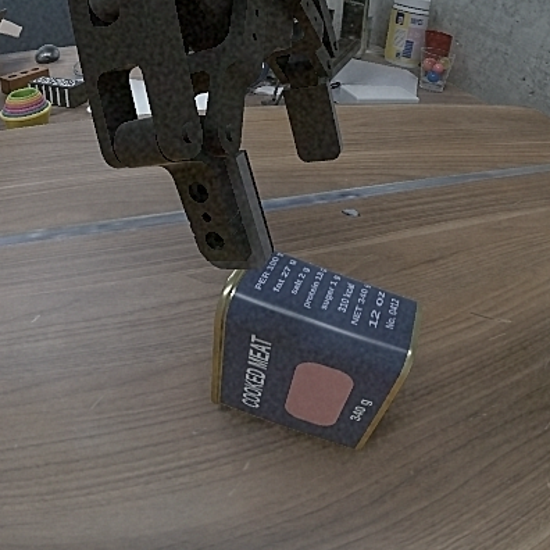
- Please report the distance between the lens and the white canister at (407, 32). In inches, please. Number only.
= 41.7
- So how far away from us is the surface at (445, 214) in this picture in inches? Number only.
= 17.5
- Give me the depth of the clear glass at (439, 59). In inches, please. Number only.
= 35.5
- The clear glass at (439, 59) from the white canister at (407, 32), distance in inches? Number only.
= 8.9
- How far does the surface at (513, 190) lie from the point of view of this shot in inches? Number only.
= 19.8
